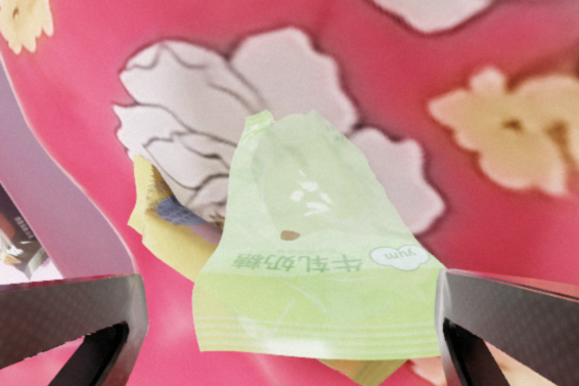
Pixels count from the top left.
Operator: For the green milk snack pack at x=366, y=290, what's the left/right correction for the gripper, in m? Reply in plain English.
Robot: With respect to the gripper tips, the lateral displacement of the green milk snack pack at x=366, y=290 is 0.019 meters to the right.
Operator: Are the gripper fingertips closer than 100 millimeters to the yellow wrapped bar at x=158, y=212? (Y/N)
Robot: Y
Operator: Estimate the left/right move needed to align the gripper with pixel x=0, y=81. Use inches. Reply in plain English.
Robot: To line the gripper up with pixel x=0, y=81, it needs to move 5.0 inches to the left.
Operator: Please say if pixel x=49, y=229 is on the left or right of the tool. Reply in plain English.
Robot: To line up with pixel x=49, y=229, the gripper must shift left.
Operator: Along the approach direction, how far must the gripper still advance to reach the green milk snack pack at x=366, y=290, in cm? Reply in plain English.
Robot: To be level with the green milk snack pack at x=366, y=290, the gripper must still advance 2.1 centimeters.
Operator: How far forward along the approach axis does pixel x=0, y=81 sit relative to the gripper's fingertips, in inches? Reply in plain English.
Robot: For the fingertips to be even with pixel x=0, y=81, the arm must advance 3.3 inches.
